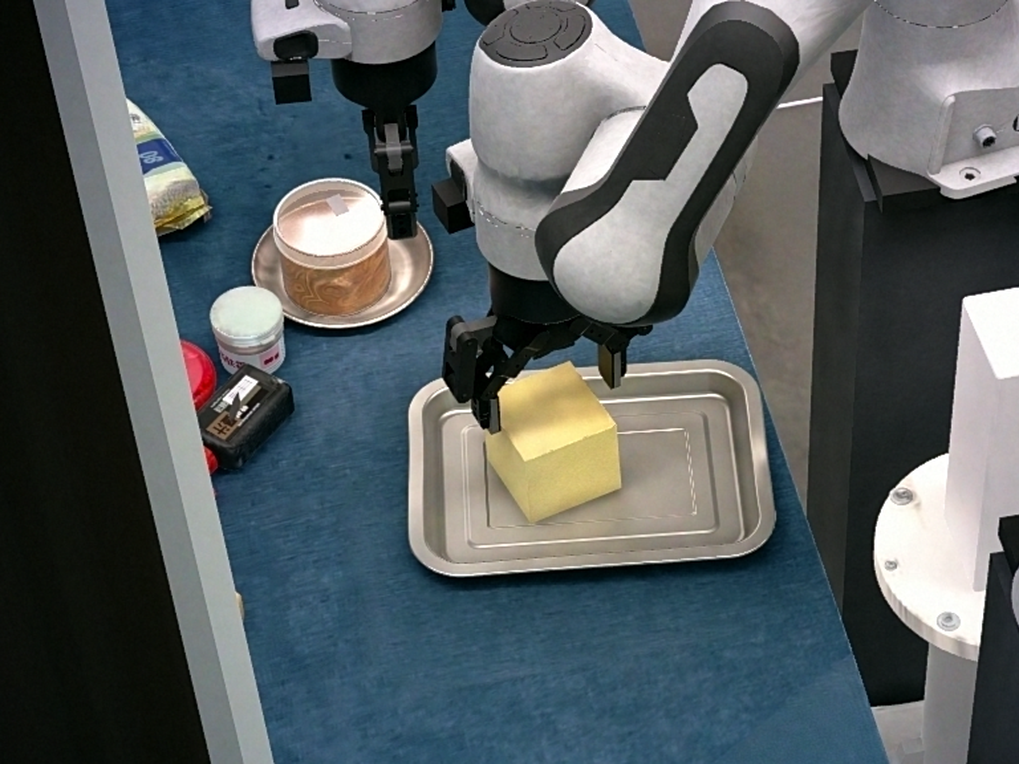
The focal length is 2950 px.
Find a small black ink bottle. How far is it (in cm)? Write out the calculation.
Pixel: (230, 414)
Edges: (217, 390), (267, 439)
Size in the image = sqrt((267 - 217)**2 + (439 - 390)**2) = 70 px
True size ~ 5.0 cm
Distance = focal length * true size / size in the image = 2950 * 5.0 / 70 = 210.7 cm
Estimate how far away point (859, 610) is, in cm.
267.8
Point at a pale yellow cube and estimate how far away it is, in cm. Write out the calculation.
Pixel: (575, 446)
Edges: (526, 378), (577, 505)
Size in the image = sqrt((577 - 526)**2 + (505 - 378)**2) = 137 px
True size ~ 9.6 cm
Distance = focal length * true size / size in the image = 2950 * 9.6 / 137 = 206.7 cm
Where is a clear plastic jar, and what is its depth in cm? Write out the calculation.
Pixel: (362, 281)
Edges: (283, 287), (391, 272)
Size in the image = sqrt((391 - 283)**2 + (287 - 272)**2) = 109 px
True size ~ 8.1 cm
Distance = focal length * true size / size in the image = 2950 * 8.1 / 109 = 219.2 cm
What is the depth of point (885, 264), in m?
2.35
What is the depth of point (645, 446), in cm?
212.1
